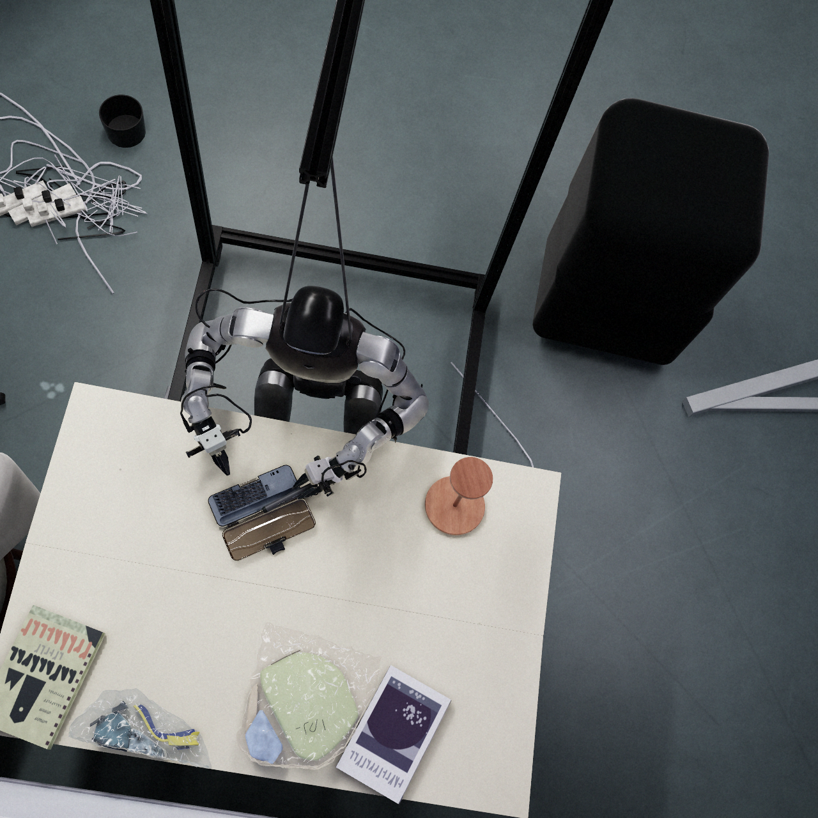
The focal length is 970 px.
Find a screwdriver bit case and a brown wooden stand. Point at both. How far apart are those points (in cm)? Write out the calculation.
Screwdriver bit case: at (276, 484), depth ≈ 227.7 cm
Brown wooden stand: at (454, 506), depth ≈ 230.7 cm
Gap in the image plane ≈ 42.0 cm
Depth gap = 230.7 - 227.7 = 3.0 cm
Straight-line distance = √(gap in the image plane² + depth gap²) = √(42.0² + 3.0²) = 42.1 cm
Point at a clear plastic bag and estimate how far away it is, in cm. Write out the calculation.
Pixel: (130, 725)
Opposite edges: (84, 710), (200, 734)
Size in the image = √((200 - 84)² + (734 - 710)²) = 118 px
Real size ≈ 24.8 cm
Distance from the camera = focal length × real size / size in the image = 970 × 24.8 / 118 = 203.9 cm
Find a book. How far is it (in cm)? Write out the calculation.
Pixel: (390, 727)
Opposite edges: (367, 785), (422, 683)
Size in the image = √((422 - 367)² + (785 - 683)²) = 116 px
Real size ≈ 24.2 cm
Distance from the camera = focal length × real size / size in the image = 970 × 24.2 / 116 = 202.4 cm
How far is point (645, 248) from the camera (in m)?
2.661
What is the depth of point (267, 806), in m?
2.775
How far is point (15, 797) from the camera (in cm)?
171.8
